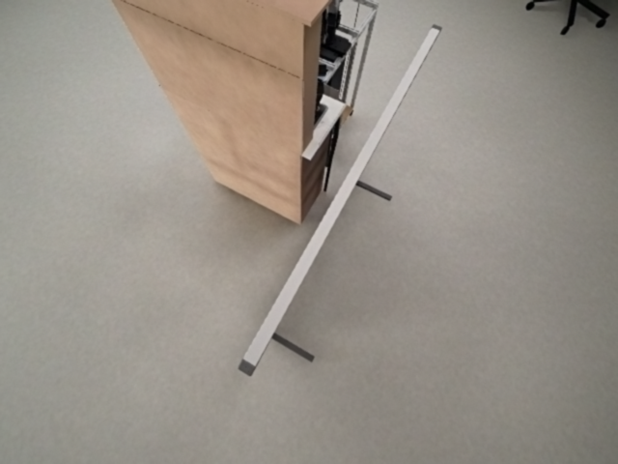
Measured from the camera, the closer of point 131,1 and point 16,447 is point 131,1.
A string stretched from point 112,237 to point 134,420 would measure 0.9 m.
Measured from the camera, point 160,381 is 1.3 m away.
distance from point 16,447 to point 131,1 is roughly 1.8 m
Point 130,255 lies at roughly 1.5 m from the camera.
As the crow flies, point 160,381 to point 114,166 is 1.3 m.
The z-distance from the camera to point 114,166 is 1.7 m.
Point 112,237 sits 1.5 m from the camera.
